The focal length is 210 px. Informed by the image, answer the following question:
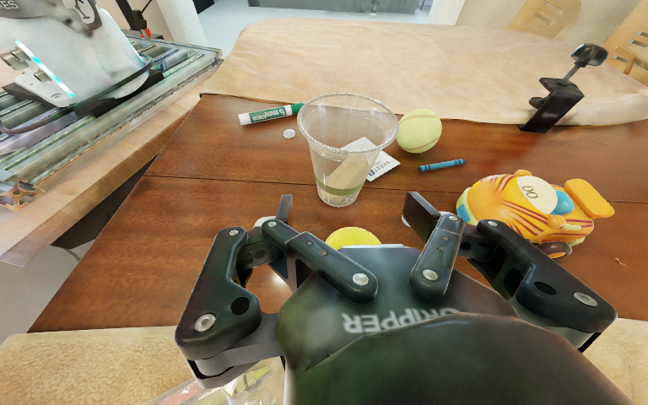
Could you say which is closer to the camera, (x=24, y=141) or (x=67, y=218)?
(x=67, y=218)

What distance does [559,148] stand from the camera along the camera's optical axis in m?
0.359

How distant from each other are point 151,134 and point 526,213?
566mm

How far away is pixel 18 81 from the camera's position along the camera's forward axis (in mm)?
380

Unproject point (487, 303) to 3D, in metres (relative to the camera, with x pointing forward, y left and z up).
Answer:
(0.073, -0.056, -0.035)

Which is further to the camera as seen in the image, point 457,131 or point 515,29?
point 515,29

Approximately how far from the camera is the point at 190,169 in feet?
0.993

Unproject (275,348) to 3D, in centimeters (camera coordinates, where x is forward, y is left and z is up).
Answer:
(6.9, 1.6, -4.8)

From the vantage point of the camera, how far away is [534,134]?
1.250 ft

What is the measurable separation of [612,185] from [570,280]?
414 mm

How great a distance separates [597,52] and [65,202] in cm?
77.8

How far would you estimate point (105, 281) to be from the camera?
21.0cm

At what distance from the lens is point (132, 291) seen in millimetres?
205

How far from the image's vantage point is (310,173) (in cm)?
30.6

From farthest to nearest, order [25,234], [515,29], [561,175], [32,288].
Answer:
[515,29] → [32,288] → [561,175] → [25,234]

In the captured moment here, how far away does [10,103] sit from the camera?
0.385 m

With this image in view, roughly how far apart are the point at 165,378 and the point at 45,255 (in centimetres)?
142.5

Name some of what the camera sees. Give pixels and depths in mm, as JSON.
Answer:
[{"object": "tennis ball", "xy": [419, 127], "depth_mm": 291}, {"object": "clear cup", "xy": [364, 128], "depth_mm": 240}, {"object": "black clamp", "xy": [566, 101], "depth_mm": 337}]
